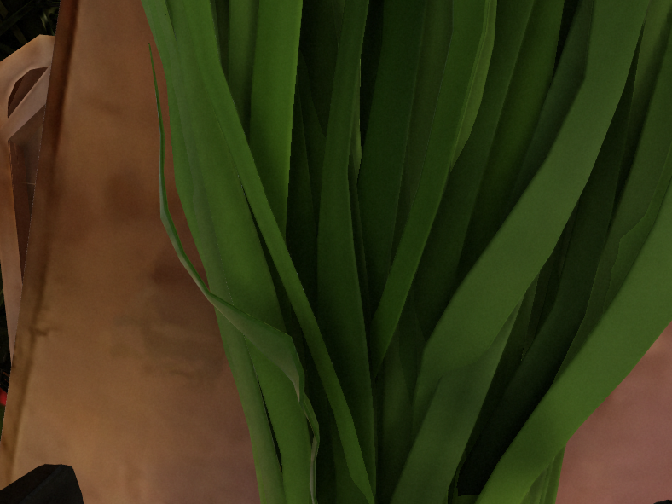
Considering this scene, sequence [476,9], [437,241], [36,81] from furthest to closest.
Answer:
[36,81]
[437,241]
[476,9]

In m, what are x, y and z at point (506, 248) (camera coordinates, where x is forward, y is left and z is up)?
(0.099, -0.028, 0.001)

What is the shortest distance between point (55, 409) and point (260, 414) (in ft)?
0.35

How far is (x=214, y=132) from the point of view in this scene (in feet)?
0.38

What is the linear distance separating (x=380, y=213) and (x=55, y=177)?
0.12 meters

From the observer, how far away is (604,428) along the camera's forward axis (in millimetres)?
176

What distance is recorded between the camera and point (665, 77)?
110 millimetres

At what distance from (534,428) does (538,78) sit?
65 mm

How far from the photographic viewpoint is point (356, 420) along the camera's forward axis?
0.12 m

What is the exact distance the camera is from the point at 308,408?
0.11 meters

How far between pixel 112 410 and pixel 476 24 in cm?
16.8

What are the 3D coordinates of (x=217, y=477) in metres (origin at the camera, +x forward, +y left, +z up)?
(0.201, 0.039, -0.075)

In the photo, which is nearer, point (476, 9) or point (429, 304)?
point (476, 9)

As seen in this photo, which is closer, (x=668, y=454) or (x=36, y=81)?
(x=668, y=454)

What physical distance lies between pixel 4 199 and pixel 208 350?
8.5 cm

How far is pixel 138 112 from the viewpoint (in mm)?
173

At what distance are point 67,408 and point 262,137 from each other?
13.7 cm

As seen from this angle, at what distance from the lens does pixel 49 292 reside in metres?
0.19

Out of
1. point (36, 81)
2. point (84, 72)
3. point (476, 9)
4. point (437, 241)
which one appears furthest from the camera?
point (36, 81)

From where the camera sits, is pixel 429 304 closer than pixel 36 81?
Yes

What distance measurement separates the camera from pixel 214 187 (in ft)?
0.40

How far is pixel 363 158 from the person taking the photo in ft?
0.36

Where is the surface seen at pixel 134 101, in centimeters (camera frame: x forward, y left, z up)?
(17.3, 5.5, 4.1)
